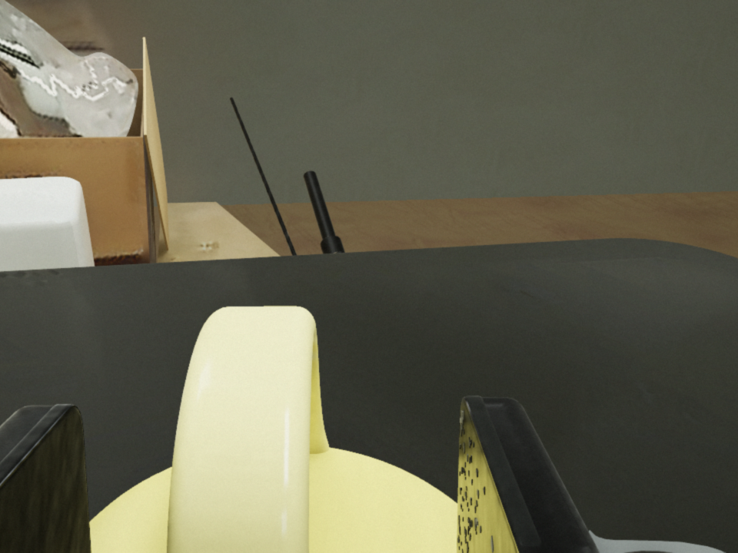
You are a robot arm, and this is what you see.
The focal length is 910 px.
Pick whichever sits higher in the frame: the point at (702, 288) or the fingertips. the point at (702, 288)
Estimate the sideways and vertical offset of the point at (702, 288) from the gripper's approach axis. 0.174 m right / 0.051 m down
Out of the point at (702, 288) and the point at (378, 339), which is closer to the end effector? the point at (378, 339)
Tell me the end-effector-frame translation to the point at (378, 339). 0.019 m right / 0.058 m down / 0.263 m forward
